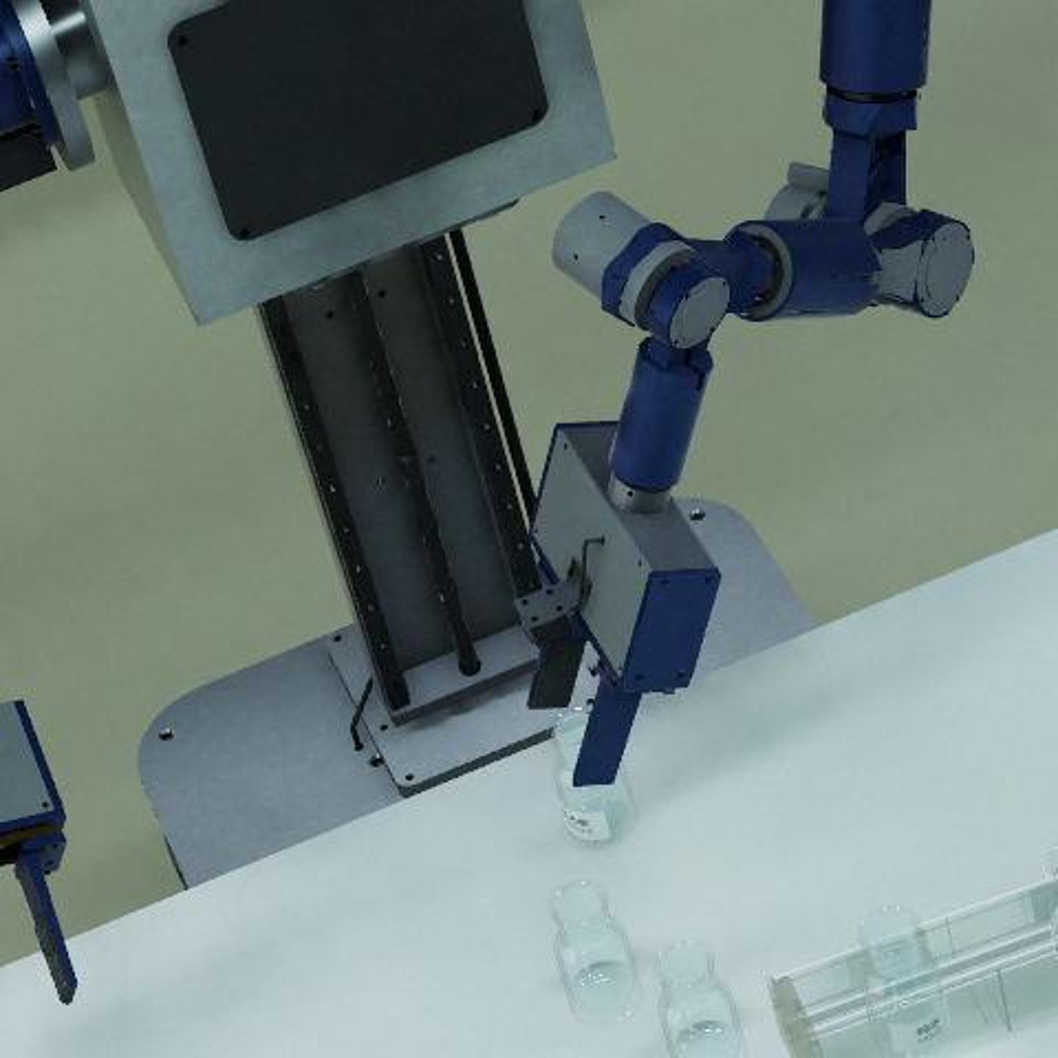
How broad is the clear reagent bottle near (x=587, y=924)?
Around 0.04 metres.
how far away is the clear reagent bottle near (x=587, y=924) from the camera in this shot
Around 2.49 metres.
